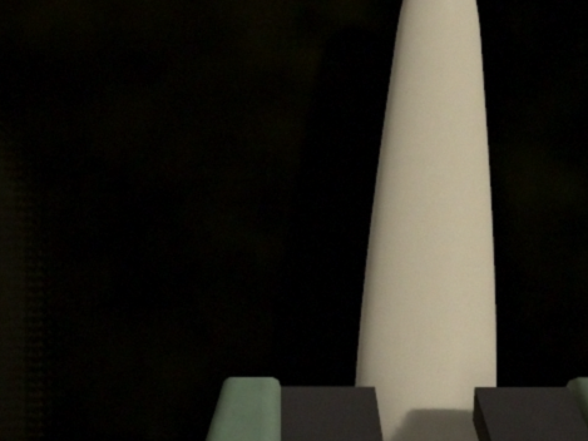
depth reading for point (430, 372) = 11 centimetres
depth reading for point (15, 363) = 13 centimetres
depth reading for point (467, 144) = 12 centimetres
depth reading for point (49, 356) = 13 centimetres
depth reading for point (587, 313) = 14 centimetres
